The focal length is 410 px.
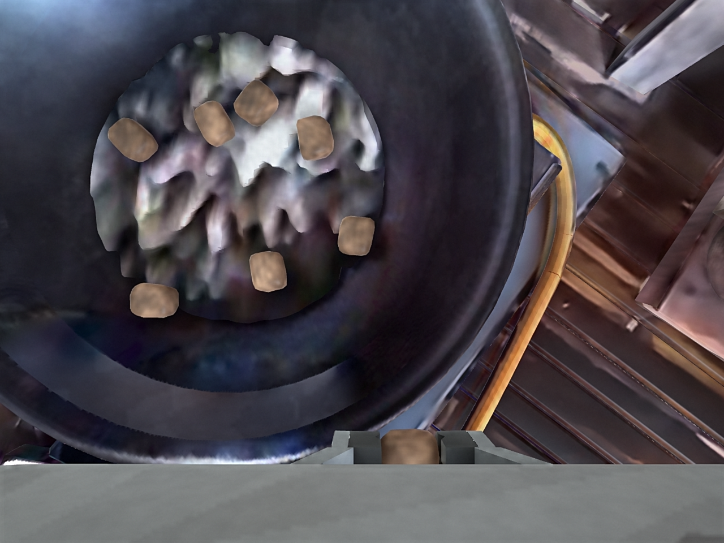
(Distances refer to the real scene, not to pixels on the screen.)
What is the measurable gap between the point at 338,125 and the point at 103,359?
0.170 m

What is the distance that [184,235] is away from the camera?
0.729 feet

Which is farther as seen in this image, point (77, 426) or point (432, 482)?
point (77, 426)

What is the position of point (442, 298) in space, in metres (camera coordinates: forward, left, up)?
(0.186, -0.037, -0.012)

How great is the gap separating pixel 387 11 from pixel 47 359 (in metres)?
0.228

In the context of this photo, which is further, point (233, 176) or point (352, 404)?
point (233, 176)

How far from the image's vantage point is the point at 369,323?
208 mm

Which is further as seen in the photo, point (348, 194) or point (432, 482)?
point (348, 194)

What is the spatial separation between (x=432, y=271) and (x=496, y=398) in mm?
196

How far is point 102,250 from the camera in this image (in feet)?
0.722

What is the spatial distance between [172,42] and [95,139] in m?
0.067

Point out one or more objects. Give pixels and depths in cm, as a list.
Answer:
- orange gas hose [568, 201]: 35.1 cm

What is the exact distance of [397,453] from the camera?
0.124 metres

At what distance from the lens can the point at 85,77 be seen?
8.32 inches

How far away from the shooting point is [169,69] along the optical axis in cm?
22.2

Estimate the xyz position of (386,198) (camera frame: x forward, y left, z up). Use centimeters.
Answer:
(22.1, -1.3, 4.0)

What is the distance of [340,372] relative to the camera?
7.78 inches

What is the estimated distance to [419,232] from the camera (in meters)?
0.209
